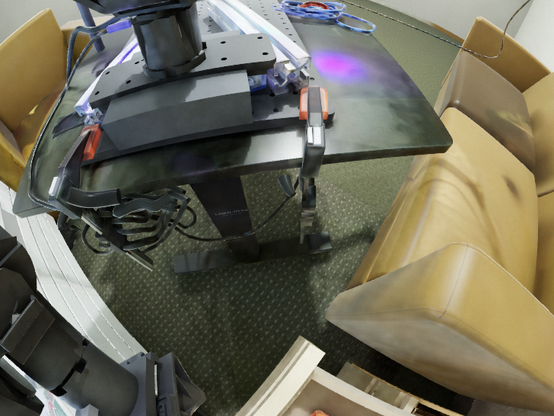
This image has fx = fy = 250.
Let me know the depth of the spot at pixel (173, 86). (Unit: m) 0.194
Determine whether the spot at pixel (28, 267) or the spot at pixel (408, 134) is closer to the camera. spot at pixel (28, 267)
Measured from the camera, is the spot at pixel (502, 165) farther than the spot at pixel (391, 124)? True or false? true
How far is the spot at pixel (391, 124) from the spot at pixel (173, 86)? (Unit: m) 0.233
